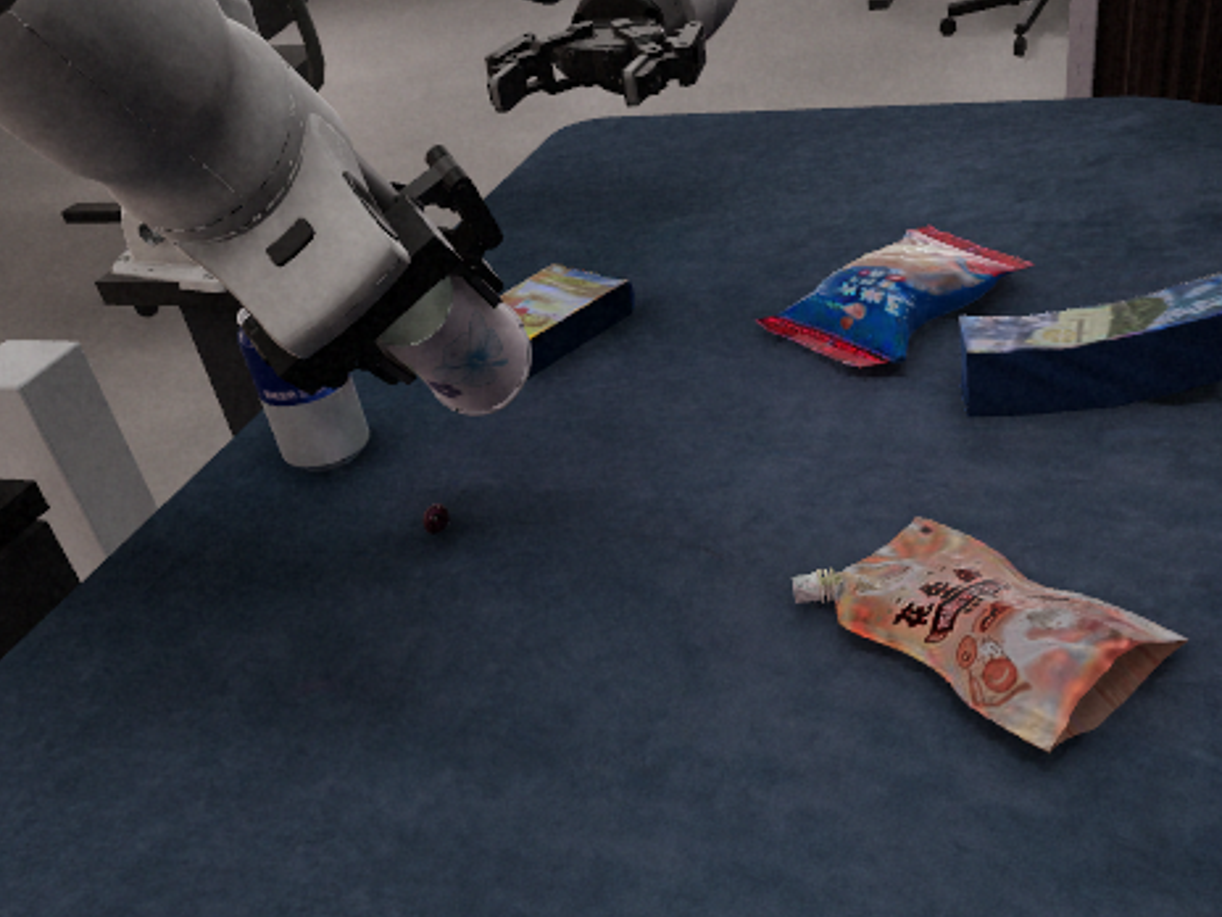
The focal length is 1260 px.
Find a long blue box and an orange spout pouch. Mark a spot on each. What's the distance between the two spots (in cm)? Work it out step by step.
Long blue box: at (1102, 362), depth ≈ 81.6 cm
Orange spout pouch: at (975, 612), depth ≈ 65.1 cm
Offset in the image plane ≈ 20.4 cm
Depth offset = 81.6 − 65.1 = 16.5 cm
Distance = √(offset in the image plane² + depth offset²) = √(20.4² + 16.5²) = 26.2 cm
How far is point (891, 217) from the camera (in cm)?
113.2
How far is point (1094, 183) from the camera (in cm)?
113.3
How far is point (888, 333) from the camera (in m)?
0.91
